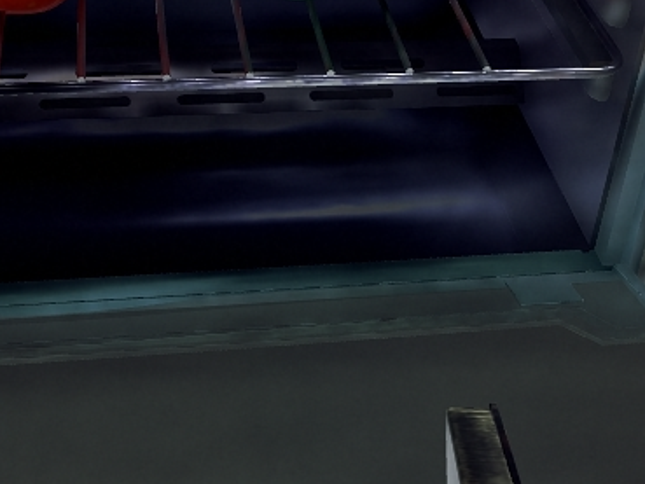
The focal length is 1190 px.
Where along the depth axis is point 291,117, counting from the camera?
Depth: 365 mm.
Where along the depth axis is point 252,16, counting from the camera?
Depth: 404 mm.
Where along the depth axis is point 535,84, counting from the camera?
Depth: 344 mm.
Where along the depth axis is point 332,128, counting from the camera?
Depth: 362 mm.
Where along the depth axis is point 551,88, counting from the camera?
Depth: 331 mm.
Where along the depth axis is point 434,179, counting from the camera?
Depth: 344 mm.
